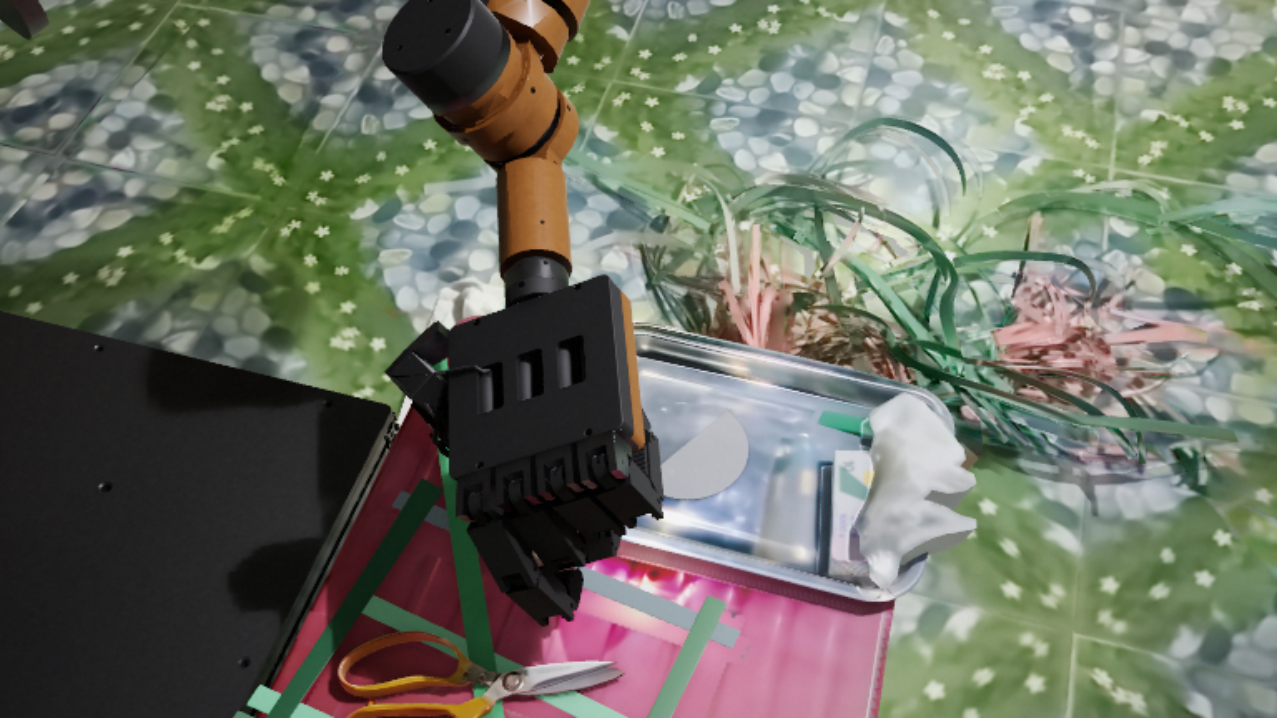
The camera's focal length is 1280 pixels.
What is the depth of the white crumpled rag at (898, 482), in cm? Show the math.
Real size ≈ 10.4 cm
Opposite edges: (873, 440), (939, 551)
Size in pixels = √((939 − 873)² + (551 − 440)²) = 129 px
Depth = focal length × real size / size in pixels = 1280 × 10.4 / 129 = 103.2 cm
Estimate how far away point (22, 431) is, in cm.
116.5
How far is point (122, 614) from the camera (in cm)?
105.1
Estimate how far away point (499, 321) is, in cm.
86.7
